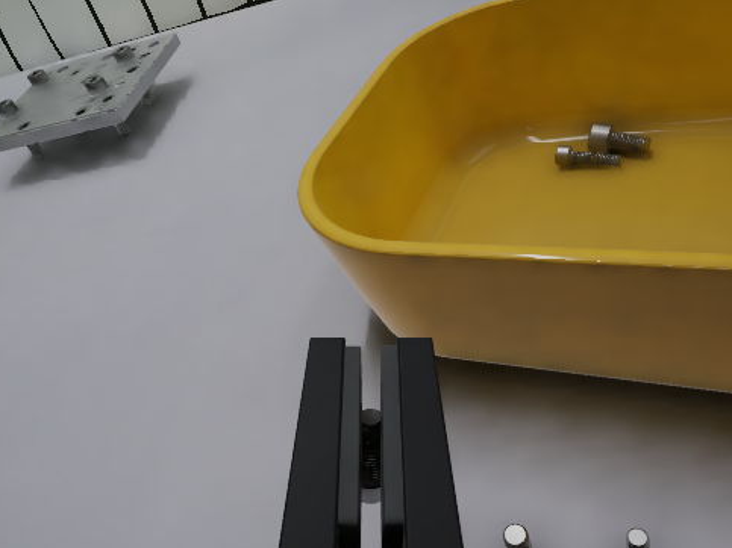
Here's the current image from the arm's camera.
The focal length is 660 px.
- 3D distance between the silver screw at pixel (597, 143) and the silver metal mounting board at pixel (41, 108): 15 inches
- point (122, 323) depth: 12 inches
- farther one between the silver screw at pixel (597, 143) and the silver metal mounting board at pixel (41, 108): the silver metal mounting board
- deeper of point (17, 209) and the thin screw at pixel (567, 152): point (17, 209)
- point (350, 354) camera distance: 5 inches
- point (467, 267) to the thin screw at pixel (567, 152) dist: 5 inches
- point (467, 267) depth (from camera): 7 inches
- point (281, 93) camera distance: 17 inches
